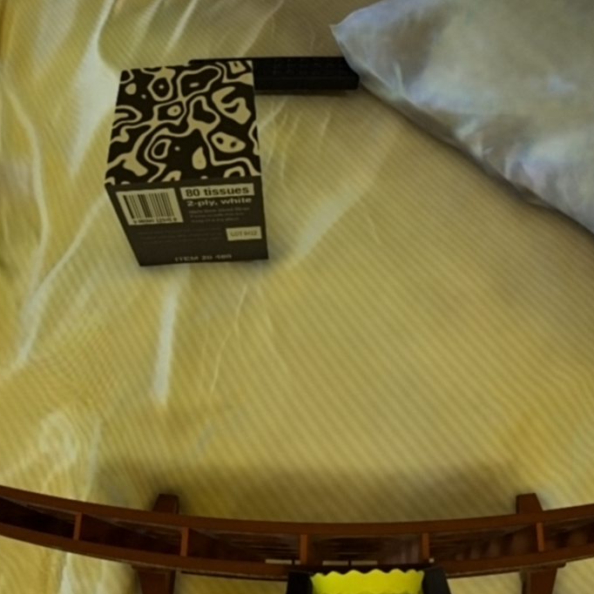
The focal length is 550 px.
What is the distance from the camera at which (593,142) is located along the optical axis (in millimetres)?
402

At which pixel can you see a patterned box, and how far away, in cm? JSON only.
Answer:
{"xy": [209, 185], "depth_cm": 37.4}

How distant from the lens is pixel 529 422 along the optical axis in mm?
389

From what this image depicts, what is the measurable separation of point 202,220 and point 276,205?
100 mm

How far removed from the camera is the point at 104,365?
410 millimetres

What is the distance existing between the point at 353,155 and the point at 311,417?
25.1 centimetres

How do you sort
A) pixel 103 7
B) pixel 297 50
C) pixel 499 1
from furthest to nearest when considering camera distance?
1. pixel 103 7
2. pixel 297 50
3. pixel 499 1

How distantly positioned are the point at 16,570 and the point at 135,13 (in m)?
0.596

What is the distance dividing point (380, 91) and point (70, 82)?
351 mm

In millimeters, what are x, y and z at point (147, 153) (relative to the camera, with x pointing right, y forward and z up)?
(-109, 377, 101)

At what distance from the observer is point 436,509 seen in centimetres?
36.7

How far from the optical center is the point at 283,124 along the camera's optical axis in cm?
52.5

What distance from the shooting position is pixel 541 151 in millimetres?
446

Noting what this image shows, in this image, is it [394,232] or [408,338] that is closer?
[408,338]

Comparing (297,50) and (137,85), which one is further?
(297,50)

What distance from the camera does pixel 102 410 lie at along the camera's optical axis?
0.389 m

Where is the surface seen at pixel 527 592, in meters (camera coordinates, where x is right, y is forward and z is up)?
(0.156, 0.330, -0.215)

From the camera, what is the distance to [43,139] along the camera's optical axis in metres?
0.521
